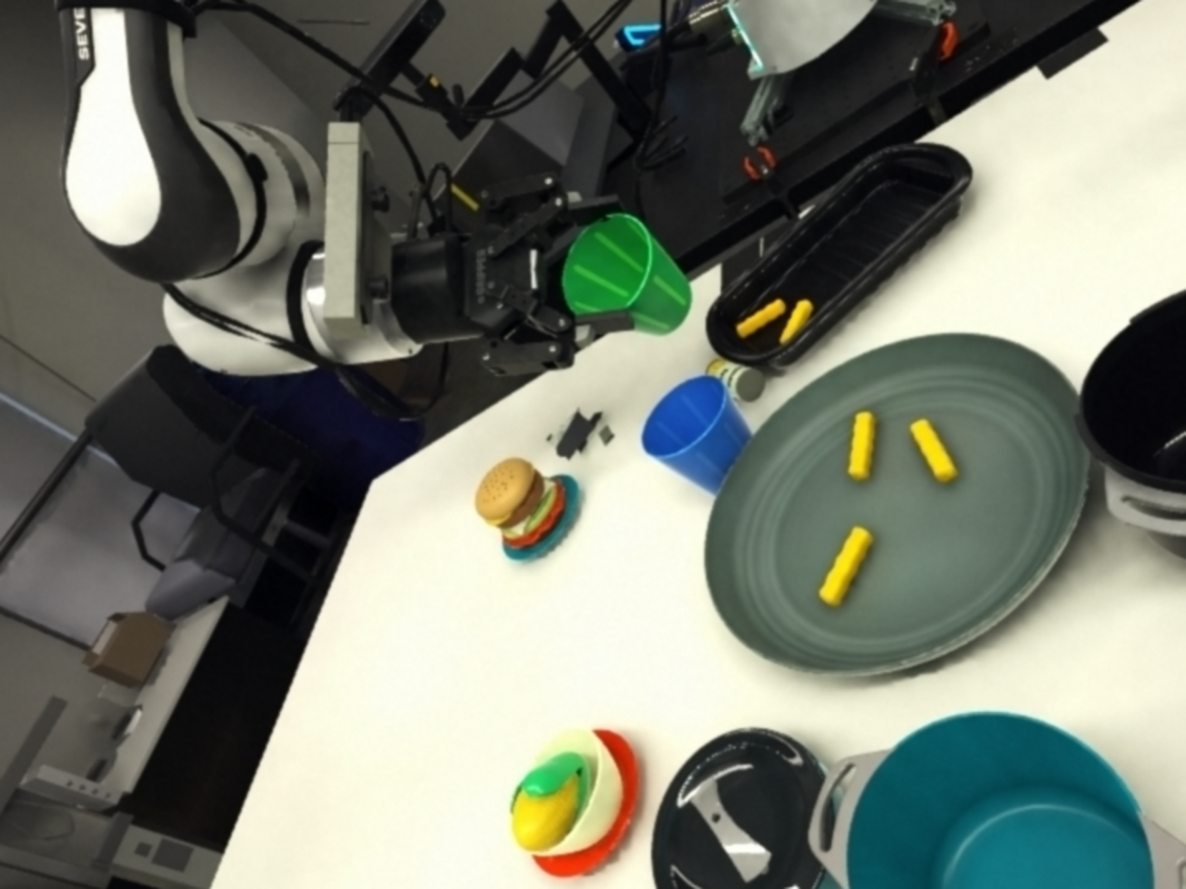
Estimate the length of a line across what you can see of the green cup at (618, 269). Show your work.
Real size ≈ 9.7 cm
Edges: (568, 254), (692, 293)
Apparent size = √((692 - 568)² + (293 - 254)²) = 130 px
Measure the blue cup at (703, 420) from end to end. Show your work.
Real size ≈ 7.9 cm
Edges: (673, 471), (725, 384)
Apparent size = √((725 - 673)² + (471 - 384)²) = 101 px
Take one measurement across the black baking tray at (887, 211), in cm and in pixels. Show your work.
Real size ≈ 25.6 cm
Edges: (724, 358), (953, 149)
Apparent size = √((953 - 724)² + (358 - 149)²) = 310 px
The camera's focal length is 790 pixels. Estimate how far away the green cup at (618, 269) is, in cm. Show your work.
Depth = focal length × real size / apparent size = 790 × 9.7 / 130 = 58.9 cm
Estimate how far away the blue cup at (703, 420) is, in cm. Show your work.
Depth = focal length × real size / apparent size = 790 × 7.9 / 101 = 61.8 cm
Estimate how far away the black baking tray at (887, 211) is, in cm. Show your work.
Depth = focal length × real size / apparent size = 790 × 25.6 / 310 = 65.2 cm
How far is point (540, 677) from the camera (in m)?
0.647
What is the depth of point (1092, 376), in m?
0.379
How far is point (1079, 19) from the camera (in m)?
0.700
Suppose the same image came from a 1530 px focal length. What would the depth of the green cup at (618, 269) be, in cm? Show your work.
Depth = focal length × real size / apparent size = 1530 × 9.7 / 130 = 114.2 cm
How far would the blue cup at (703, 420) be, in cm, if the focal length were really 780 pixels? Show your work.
Depth = focal length × real size / apparent size = 780 × 7.9 / 101 = 61.0 cm
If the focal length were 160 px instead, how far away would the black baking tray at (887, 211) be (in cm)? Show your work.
Depth = focal length × real size / apparent size = 160 × 25.6 / 310 = 13.2 cm
